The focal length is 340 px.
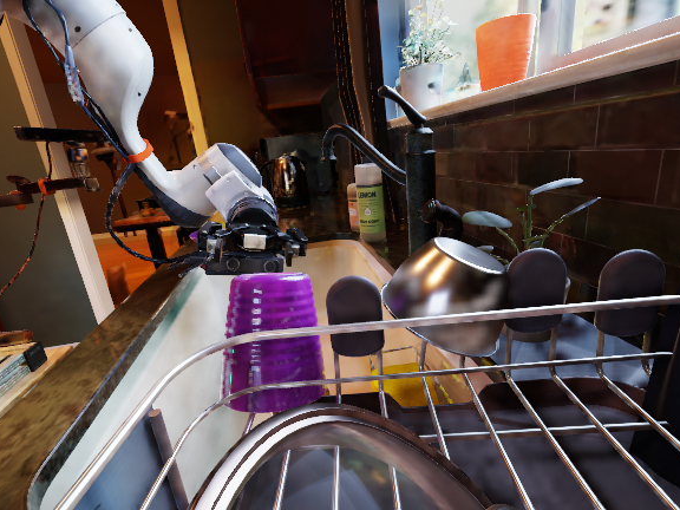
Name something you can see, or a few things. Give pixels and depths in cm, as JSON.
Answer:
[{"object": "drying rack", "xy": [571, 438], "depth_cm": 24.2}, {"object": "orange cup", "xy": [509, 33], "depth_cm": 45.1}, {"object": "small potted plant", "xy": [575, 181], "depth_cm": 30.7}, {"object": "sink side sprayer", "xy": [450, 222], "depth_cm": 49.1}, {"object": "kettle", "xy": [296, 195], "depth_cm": 143.9}, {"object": "large potted plant", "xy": [412, 82], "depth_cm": 72.7}]

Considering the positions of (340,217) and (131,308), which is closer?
(131,308)

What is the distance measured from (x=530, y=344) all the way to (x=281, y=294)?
288mm

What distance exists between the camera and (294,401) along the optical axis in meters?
0.217

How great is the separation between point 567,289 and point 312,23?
4.300ft

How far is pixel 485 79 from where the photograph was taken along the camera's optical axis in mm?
489

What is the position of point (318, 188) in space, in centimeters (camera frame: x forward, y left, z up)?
(176.2, 11.4, 34.3)

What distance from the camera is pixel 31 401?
360 mm

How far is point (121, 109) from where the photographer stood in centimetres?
52.0

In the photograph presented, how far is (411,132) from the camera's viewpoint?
21.35 inches

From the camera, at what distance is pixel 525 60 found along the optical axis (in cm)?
46.8

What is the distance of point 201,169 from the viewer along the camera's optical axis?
0.603 meters

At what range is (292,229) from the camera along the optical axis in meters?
0.538

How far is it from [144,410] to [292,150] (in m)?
1.650

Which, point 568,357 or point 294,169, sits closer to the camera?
point 568,357

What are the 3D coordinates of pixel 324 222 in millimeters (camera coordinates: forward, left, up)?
(1091, 52, 104)

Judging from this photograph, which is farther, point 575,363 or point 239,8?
point 239,8

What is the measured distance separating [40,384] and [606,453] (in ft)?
1.783
